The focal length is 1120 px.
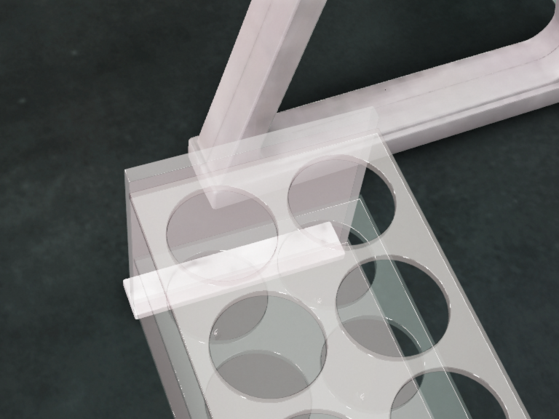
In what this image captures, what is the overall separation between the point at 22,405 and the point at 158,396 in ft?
0.138

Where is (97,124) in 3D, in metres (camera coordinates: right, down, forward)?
(-0.067, -0.031, 0.410)

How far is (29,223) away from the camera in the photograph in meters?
0.384

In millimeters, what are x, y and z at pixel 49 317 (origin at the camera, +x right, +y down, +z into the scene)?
(-75, 35, 366)

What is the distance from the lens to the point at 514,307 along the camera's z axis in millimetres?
383

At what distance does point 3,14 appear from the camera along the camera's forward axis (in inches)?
17.12

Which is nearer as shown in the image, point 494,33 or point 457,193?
point 457,193

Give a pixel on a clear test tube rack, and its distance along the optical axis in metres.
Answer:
[288,298], 0.294 metres

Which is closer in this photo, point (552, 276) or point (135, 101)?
point (552, 276)

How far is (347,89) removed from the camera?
0.429 meters

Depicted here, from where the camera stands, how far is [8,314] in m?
0.365

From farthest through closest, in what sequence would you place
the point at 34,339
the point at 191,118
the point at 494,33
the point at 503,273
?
the point at 494,33 → the point at 191,118 → the point at 503,273 → the point at 34,339

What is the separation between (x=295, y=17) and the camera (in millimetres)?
326

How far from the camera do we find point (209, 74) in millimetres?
427

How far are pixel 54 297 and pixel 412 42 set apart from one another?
176 millimetres

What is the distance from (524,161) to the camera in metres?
0.417

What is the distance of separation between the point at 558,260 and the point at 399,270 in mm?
58
